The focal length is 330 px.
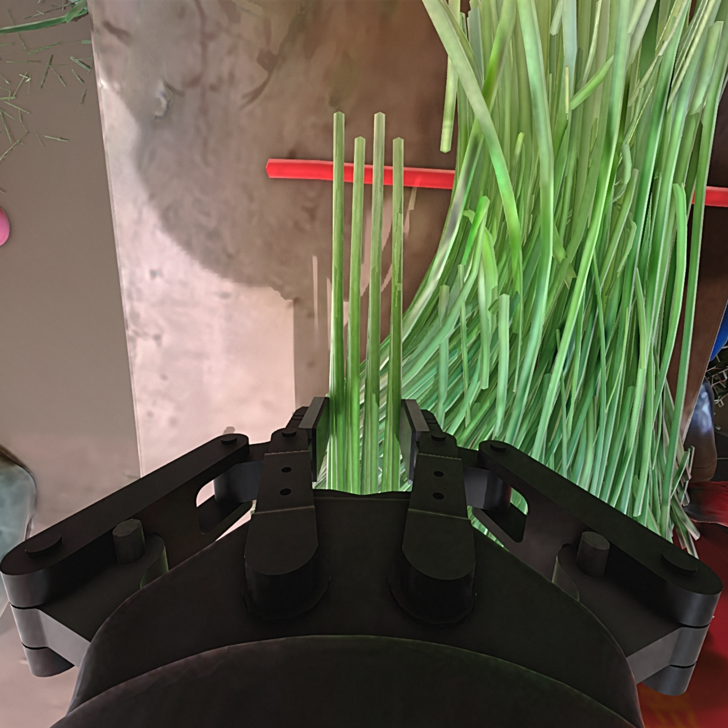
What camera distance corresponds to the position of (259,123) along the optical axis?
0.698 ft

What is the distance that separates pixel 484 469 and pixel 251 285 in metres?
0.199

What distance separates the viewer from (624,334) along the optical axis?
0.171m

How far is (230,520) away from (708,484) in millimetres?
370

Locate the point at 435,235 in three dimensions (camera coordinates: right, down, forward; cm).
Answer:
(4.9, -8.7, 22.5)

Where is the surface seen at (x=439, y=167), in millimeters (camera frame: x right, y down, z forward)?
(49, -127, 215)

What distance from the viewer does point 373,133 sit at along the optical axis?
0.212 metres

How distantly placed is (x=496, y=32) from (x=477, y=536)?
0.653 feet

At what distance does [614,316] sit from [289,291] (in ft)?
0.645

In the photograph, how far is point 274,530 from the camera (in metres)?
0.059

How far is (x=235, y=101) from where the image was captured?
210 mm

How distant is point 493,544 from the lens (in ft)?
0.225

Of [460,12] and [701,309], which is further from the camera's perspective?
[701,309]

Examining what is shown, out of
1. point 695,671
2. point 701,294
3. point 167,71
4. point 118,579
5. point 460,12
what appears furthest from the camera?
point 695,671

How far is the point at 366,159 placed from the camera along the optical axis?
21.5cm

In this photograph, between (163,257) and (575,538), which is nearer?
(575,538)

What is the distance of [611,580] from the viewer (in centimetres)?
6.8
